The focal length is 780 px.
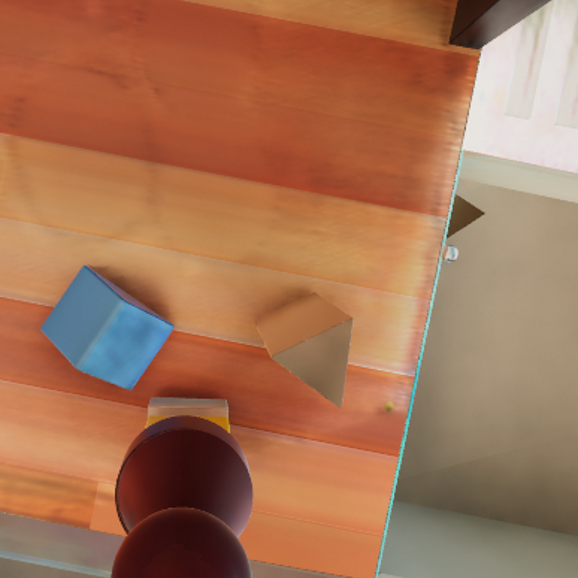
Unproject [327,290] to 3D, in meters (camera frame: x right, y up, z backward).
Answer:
(0.014, 0.000, -0.290)

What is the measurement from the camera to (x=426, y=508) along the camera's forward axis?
1.298 ft

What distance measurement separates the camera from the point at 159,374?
0.939 feet

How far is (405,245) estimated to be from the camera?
29.2 centimetres

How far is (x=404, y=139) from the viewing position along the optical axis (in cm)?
28.8

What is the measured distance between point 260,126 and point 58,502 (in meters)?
0.16

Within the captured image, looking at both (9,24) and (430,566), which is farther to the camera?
(430,566)

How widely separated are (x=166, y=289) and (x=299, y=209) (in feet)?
0.19

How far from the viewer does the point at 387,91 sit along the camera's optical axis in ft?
0.94

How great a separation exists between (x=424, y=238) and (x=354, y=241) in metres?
0.03

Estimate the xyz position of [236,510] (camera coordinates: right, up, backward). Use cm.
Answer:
(-1.4, -5.9, -21.3)

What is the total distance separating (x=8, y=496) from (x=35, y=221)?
103 mm

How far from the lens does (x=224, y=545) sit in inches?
6.67

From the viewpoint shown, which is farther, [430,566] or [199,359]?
[430,566]

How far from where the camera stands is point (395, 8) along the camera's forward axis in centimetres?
28.3

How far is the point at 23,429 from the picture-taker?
28.3cm

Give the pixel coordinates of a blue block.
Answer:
[117,332]
